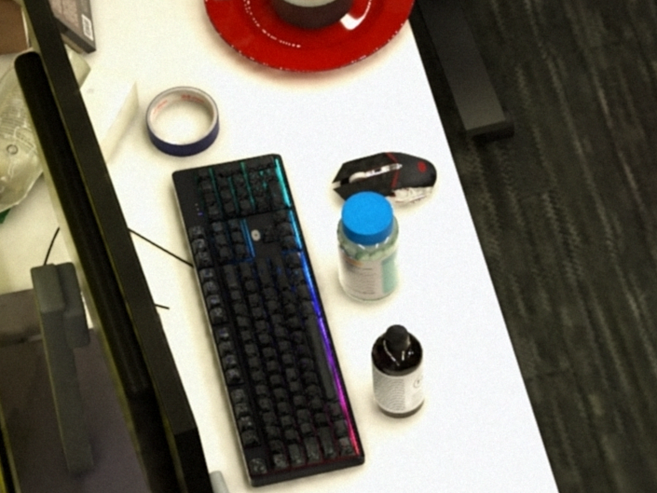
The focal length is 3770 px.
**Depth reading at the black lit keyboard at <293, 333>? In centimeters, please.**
Approx. 432cm.

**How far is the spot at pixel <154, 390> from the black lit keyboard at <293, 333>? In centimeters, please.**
Approx. 54cm.

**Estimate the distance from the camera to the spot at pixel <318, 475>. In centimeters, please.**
Approx. 425cm.

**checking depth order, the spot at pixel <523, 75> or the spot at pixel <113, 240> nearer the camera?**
The spot at pixel <113, 240>.

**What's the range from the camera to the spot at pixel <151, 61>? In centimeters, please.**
Approx. 458cm.

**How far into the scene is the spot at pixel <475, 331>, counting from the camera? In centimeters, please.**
Approx. 435cm.

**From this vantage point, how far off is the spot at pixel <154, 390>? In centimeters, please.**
Approx. 379cm.

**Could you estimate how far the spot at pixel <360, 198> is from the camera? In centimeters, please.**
Approx. 429cm.

